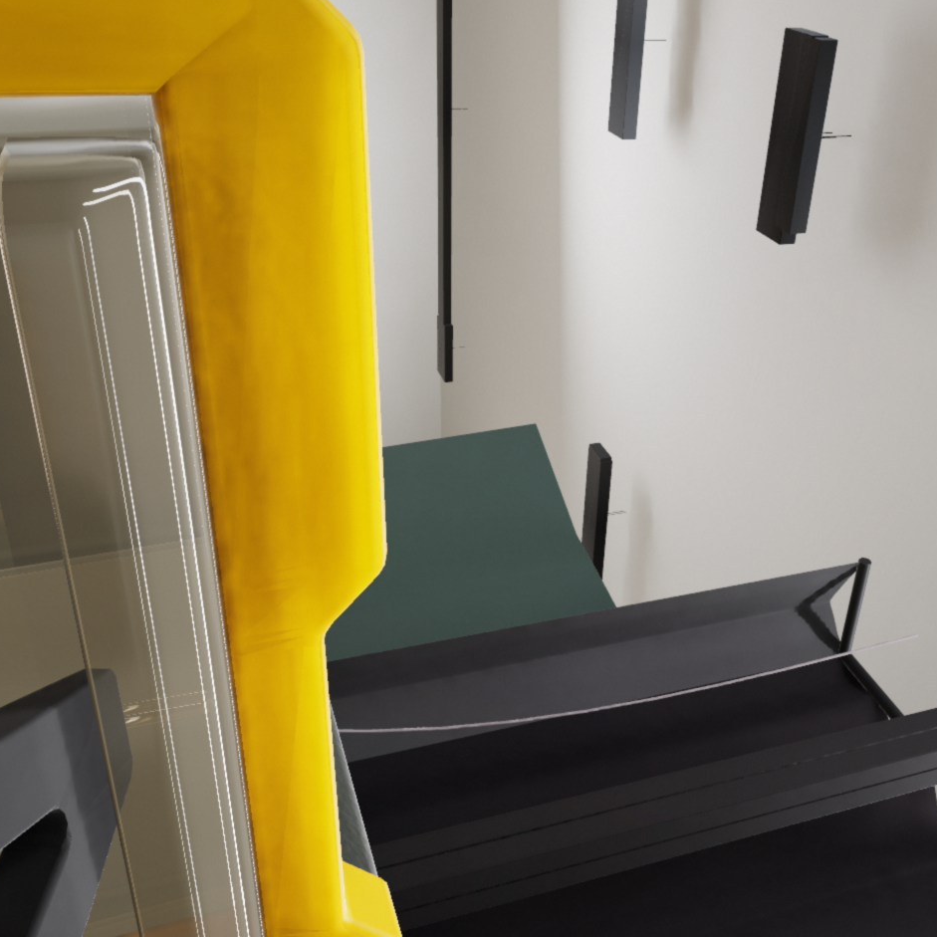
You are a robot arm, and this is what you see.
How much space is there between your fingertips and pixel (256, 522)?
3.9 cm.
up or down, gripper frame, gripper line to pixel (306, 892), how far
4.2 cm down in the wrist view.
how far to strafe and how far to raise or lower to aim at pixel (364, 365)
Shift 2.0 cm left and 3.4 cm up.
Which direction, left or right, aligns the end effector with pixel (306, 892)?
Left for pixel (306, 892).
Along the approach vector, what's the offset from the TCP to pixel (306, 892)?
1.5 cm.
